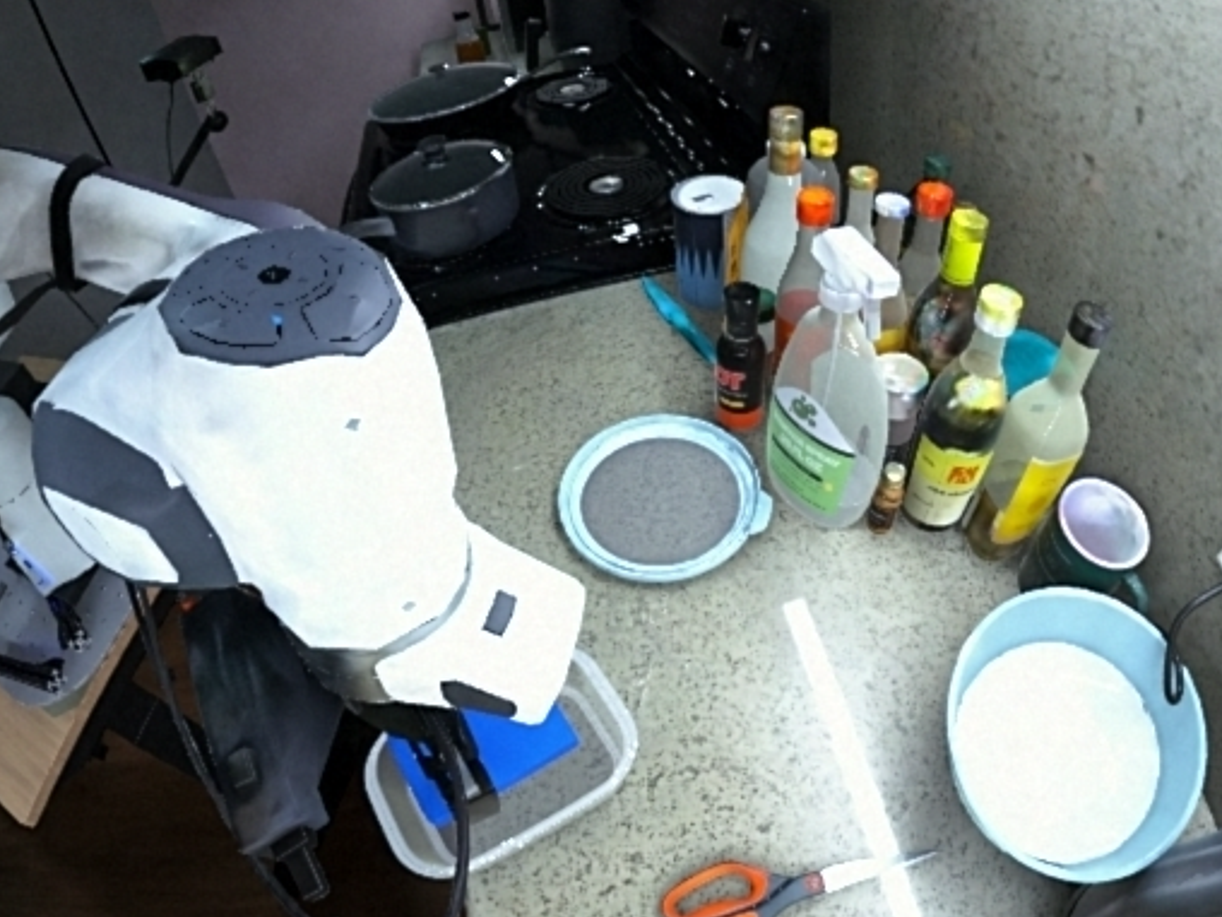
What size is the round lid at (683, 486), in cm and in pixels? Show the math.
Physical size ≈ 19.0 cm
Edges: (572, 542), (747, 454)
Apparent size = √((747 - 572)² + (542 - 454)²) = 196 px
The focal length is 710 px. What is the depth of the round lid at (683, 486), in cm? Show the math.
Distance from the camera = focal length × physical size / apparent size = 710 × 19.0 / 196 = 68.8 cm
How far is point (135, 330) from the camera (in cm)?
18.0
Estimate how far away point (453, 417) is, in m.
0.764
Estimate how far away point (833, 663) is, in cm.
55.1
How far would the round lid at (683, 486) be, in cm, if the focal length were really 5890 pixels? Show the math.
Distance from the camera = focal length × physical size / apparent size = 5890 × 19.0 / 196 = 571.0 cm
